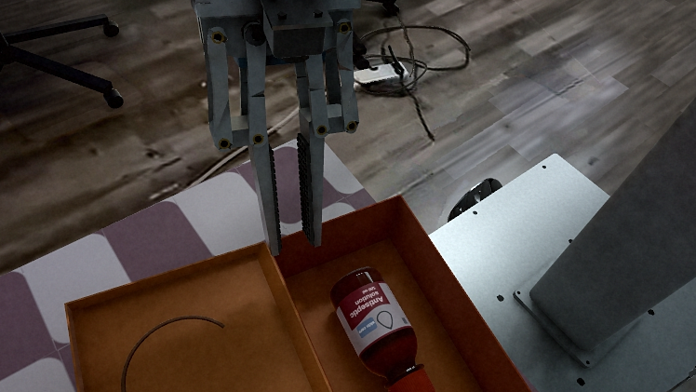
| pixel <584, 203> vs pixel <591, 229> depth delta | 351 mm |
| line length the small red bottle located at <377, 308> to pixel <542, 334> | 625 mm |
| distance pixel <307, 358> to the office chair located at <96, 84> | 1486 mm |
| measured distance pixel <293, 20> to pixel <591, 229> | 631 mm |
